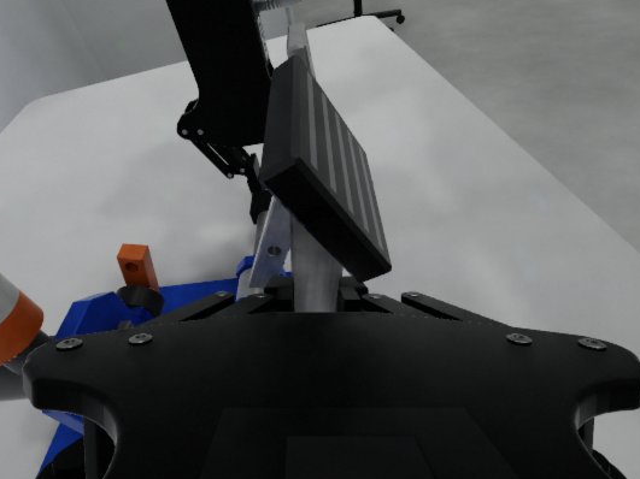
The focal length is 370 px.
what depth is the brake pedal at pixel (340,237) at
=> 6.7cm
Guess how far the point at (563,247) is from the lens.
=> 23.8cm
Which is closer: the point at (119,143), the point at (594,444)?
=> The point at (594,444)
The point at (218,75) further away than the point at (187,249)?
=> No
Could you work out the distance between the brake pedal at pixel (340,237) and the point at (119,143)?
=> 45.3cm
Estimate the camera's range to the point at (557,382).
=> 4.9cm
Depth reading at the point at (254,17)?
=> 19.0cm
